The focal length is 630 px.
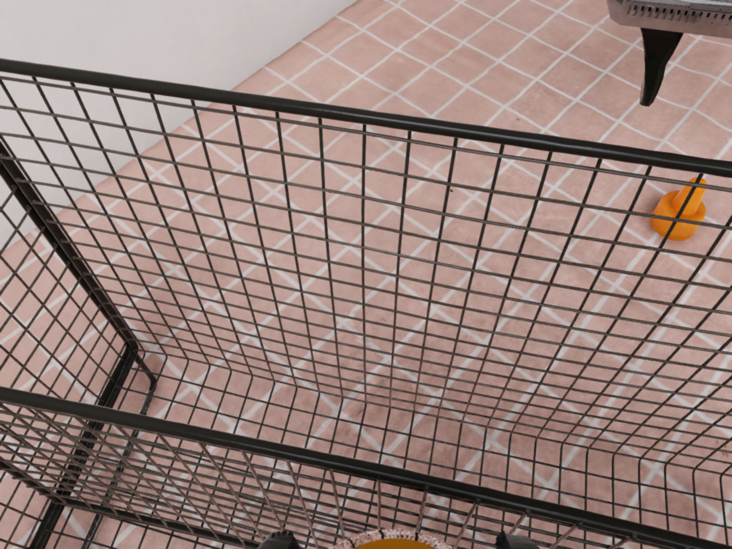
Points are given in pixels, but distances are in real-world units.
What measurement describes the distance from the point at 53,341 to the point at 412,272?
23.9 cm

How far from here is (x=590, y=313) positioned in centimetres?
21.6

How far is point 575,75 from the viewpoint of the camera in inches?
21.41

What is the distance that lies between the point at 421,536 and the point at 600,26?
0.565 m

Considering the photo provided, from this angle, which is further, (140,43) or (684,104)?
(684,104)

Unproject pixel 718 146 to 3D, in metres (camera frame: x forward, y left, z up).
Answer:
(0.493, -0.275, 0.100)

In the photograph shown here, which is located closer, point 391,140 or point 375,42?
point 391,140

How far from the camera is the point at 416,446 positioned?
364 millimetres

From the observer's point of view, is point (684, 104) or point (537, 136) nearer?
point (537, 136)

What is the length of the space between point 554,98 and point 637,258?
0.168 metres

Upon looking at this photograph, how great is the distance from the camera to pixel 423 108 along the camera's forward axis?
52.4 cm

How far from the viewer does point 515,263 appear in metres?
0.203

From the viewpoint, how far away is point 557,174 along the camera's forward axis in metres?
0.481

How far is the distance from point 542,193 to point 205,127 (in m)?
0.272

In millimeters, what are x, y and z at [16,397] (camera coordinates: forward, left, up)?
(173, 96, -34)

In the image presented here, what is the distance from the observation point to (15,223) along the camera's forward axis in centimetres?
44.6

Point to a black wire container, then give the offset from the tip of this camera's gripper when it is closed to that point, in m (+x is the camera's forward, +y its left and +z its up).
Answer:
[418, 482], offset (0.053, -0.008, 0.000)

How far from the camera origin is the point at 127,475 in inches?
9.18
